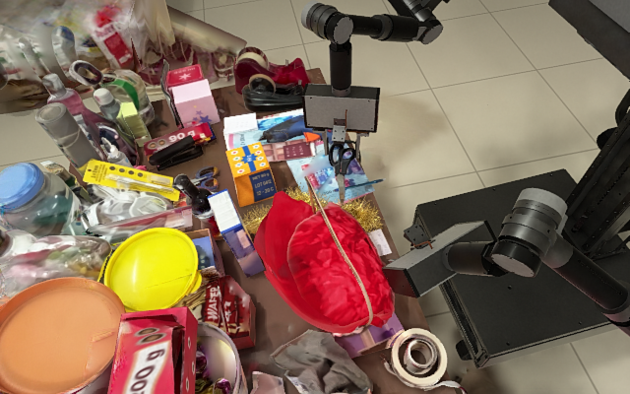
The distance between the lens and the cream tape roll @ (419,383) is 76 centimetres.
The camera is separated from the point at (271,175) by 99 centimetres.
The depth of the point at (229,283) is 83 centimetres.
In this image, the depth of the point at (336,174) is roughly 95 centimetres.
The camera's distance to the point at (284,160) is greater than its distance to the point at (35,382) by 51 centimetres.
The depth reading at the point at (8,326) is 66 centimetres.
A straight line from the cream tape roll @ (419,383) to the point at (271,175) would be 53 centimetres long.
